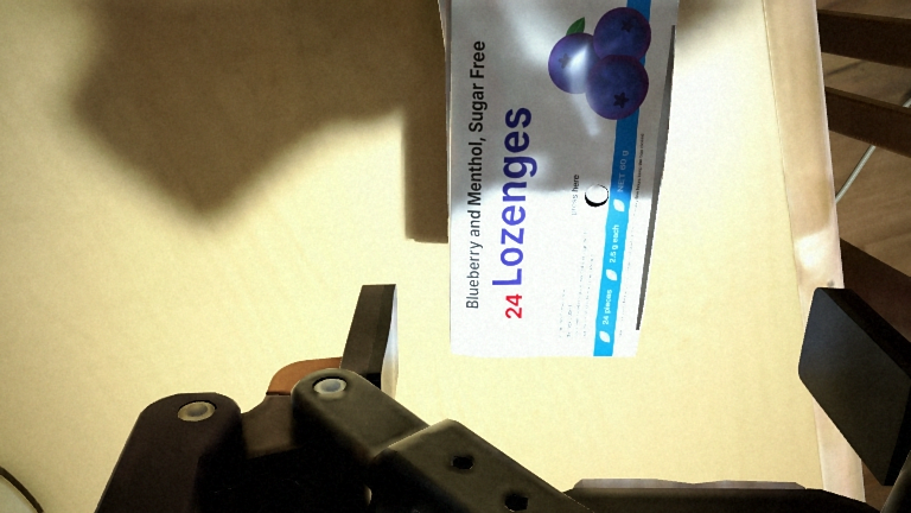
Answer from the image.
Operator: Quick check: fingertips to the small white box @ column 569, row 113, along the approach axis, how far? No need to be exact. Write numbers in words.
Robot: Seven centimetres
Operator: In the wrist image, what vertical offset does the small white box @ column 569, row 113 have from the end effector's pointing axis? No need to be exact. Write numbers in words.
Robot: Up three centimetres
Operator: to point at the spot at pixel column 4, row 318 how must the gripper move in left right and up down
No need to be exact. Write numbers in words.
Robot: Left twenty-four centimetres, down nine centimetres
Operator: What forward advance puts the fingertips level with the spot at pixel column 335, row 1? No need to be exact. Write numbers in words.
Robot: Sixteen centimetres
